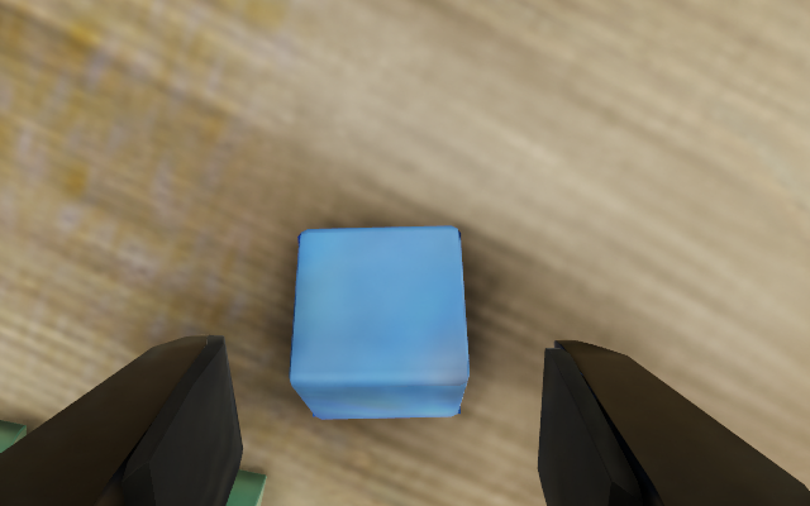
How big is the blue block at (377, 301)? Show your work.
Real size ≈ 3.8 cm
Opposite edges: (376, 227), (380, 418)
Size in pixels = √((380 - 376)² + (418 - 227)²) = 191 px
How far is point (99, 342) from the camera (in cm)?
11.7
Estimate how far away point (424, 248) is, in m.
0.106
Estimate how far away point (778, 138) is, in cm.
10.4
